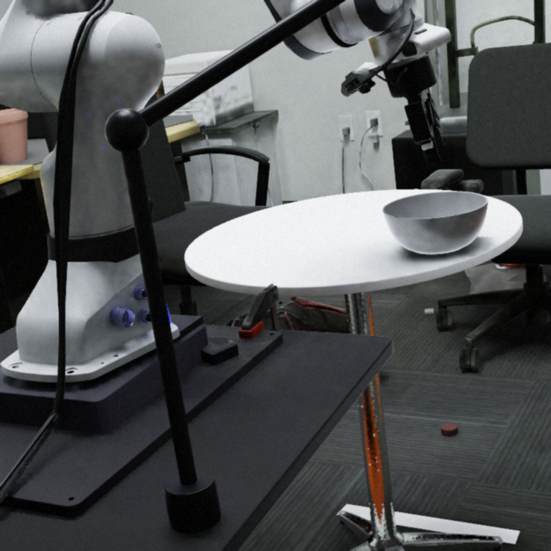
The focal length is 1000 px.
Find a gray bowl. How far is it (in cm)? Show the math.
Position in the image: (433, 227)
Edges: (386, 222), (483, 222)
Size in pixels = 483 - 386 = 97 px
Physical size ≈ 15.2 cm
Depth = focal length * physical size / size in pixels = 1000 * 15.2 / 97 = 156.7 cm
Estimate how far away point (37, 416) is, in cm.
111.9
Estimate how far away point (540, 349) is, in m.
3.010
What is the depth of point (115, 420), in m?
1.095
